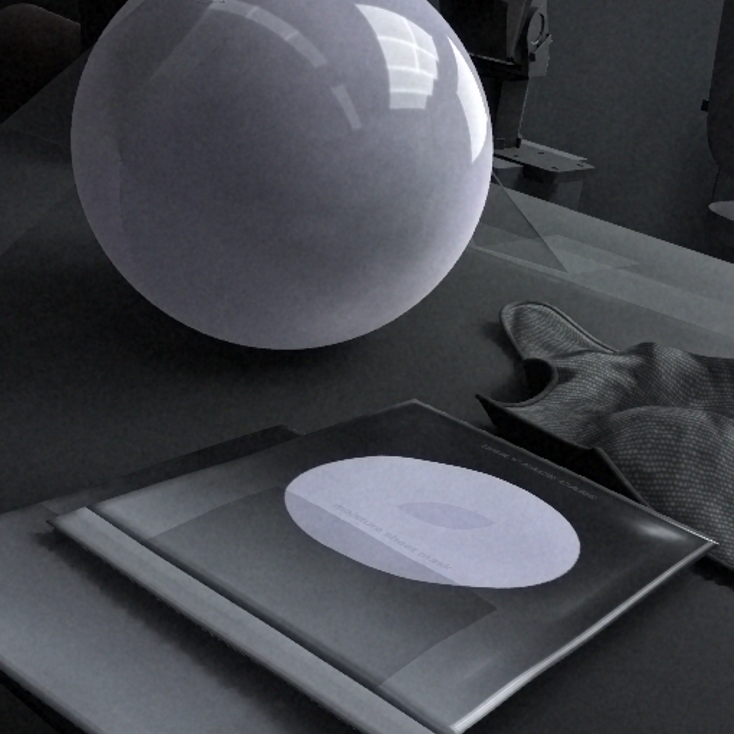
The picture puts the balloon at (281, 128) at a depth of 0.43 m.
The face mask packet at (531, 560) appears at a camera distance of 0.35 m.
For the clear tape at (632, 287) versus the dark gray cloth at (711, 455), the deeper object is the clear tape.
